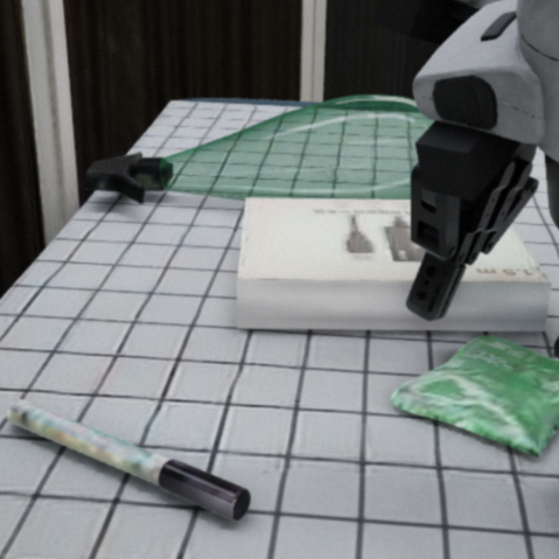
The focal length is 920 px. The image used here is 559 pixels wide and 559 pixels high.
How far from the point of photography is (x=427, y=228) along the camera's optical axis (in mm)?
525

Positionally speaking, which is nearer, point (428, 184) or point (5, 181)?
point (428, 184)

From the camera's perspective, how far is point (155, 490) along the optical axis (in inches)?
17.27

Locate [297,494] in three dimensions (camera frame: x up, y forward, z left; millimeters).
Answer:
(-103, 437, -8)

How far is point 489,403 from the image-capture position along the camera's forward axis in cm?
49.5

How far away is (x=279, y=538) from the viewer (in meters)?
0.41

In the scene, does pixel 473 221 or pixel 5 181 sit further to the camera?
pixel 5 181

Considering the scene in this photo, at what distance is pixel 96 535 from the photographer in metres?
0.41

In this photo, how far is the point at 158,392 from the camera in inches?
20.64

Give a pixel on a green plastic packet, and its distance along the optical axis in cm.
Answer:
(509, 407), 49.0 cm

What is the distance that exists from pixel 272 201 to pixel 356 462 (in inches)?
12.28

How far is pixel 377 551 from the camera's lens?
1.311ft

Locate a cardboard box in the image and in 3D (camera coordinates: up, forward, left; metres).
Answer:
(374, 311), at (-0.020, 0.594, -0.061)

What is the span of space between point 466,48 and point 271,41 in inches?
45.16

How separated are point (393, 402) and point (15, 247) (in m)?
0.86

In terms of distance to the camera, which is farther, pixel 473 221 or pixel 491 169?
pixel 473 221

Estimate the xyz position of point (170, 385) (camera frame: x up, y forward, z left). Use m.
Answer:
(-0.062, 0.532, 0.063)

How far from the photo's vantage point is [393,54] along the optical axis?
1647mm

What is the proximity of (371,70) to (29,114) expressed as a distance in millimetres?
663
